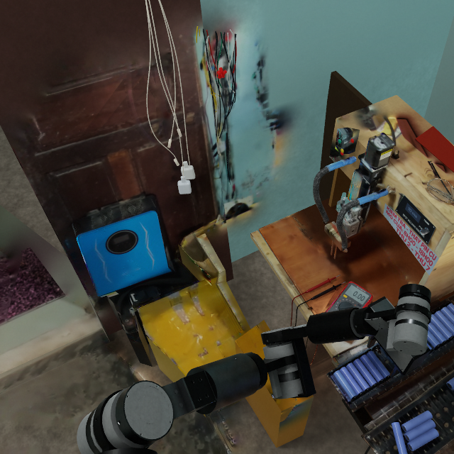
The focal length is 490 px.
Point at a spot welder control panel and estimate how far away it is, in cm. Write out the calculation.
Pixel: (413, 220)
Edge pixels: (399, 202), (431, 236)
Size in the image = sqrt((431 - 399)^2 + (236 - 202)^2) = 47 px
Real size: about 10.5 cm
Distance = focal length * real size / size in the image = 490 * 10.5 / 47 = 109.5 cm
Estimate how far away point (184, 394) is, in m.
0.86
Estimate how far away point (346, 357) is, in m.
1.22
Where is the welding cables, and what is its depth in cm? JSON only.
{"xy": [339, 225], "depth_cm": 112.2}
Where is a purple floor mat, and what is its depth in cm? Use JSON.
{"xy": [32, 277], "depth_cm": 213.0}
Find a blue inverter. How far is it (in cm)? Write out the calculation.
Pixel: (113, 245)
Edge pixels: (83, 260), (162, 233)
Size in the image = sqrt((162 - 83)^2 + (260 - 233)^2) = 83 px
Real size: about 28.5 cm
Distance = focal length * real size / size in the image = 490 * 28.5 / 83 = 168.3 cm
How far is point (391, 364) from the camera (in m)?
1.18
